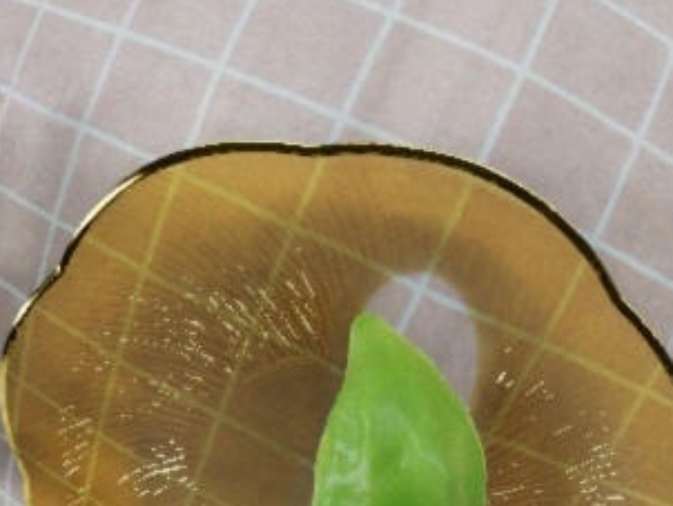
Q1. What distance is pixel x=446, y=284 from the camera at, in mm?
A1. 164 millimeters

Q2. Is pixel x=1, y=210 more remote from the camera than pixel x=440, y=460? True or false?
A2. True

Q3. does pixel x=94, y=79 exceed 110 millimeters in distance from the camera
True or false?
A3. True

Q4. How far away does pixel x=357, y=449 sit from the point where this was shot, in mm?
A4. 111 millimeters

